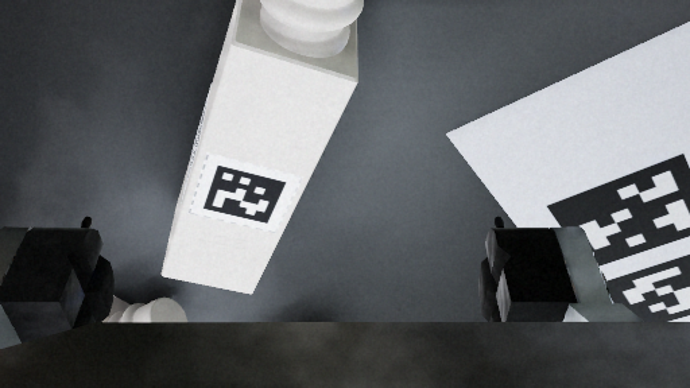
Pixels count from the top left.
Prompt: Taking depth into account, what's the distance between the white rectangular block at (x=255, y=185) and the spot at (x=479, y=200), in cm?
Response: approx 9.1 centimetres

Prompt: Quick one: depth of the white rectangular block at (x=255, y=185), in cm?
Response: Approximately 18.7 centimetres.

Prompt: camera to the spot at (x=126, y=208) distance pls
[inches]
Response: The camera is 9.6 inches from the spot at (x=126, y=208).

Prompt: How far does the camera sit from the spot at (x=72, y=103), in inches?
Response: 8.1 inches from the camera.

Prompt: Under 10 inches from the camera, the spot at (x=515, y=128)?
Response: Yes.

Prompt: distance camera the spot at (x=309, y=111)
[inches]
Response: The camera is 6.6 inches from the spot at (x=309, y=111).

